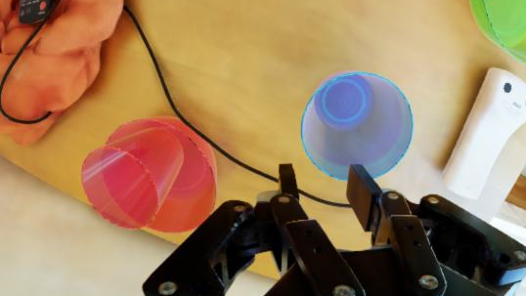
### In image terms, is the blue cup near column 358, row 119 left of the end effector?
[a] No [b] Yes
a

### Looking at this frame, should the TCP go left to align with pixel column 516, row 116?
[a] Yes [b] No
b

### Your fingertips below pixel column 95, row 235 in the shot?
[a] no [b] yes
a

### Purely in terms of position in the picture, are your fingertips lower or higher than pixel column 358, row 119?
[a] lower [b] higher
a

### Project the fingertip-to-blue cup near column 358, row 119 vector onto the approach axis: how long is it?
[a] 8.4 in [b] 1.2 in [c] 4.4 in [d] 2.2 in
c

